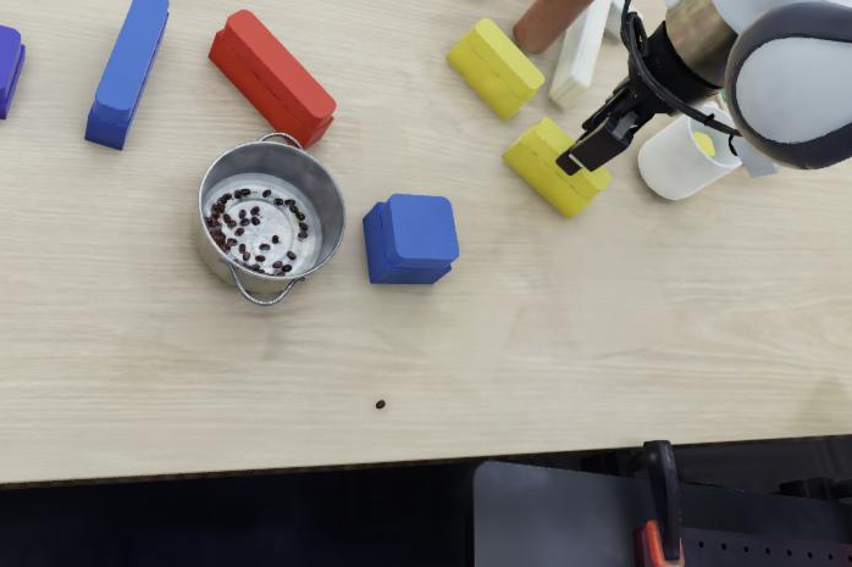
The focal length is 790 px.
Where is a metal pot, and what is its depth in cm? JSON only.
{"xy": [278, 176], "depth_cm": 69.4}
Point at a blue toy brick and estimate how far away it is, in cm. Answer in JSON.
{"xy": [421, 240], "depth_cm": 66.7}
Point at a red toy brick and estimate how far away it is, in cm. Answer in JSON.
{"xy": [259, 53], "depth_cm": 68.8}
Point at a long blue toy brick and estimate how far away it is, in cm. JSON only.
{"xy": [111, 112], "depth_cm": 61.5}
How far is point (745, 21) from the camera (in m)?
0.562
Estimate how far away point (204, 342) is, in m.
0.617
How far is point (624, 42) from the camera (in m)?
0.649
